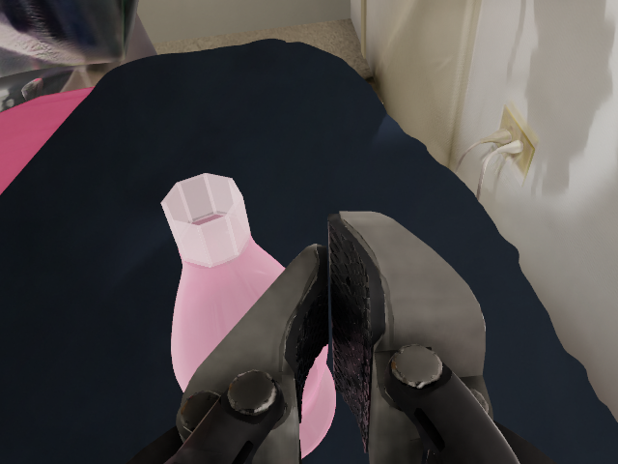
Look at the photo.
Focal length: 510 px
Depth reading at the surface at (263, 110)? Answer in cm. Answer: It's about 45.8 centimeters away.
I want to know how far the surface at (393, 366) is from the wall socket at (520, 151). Answer in cm. Answer: The distance is about 75.5 centimeters.
Find out if the wall socket at (520, 151) is farther than 200 centimeters from the camera
Write 1 for yes and 0 for no. Answer: 0
